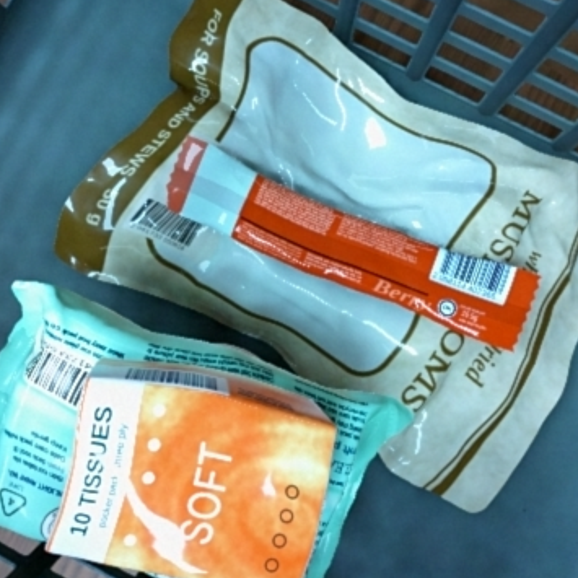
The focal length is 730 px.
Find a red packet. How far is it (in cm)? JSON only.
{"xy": [345, 238], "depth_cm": 29.5}
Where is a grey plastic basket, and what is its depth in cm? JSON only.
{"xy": [31, 131], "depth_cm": 34.0}
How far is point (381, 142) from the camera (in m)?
0.326
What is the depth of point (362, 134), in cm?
32.6
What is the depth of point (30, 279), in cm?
33.5
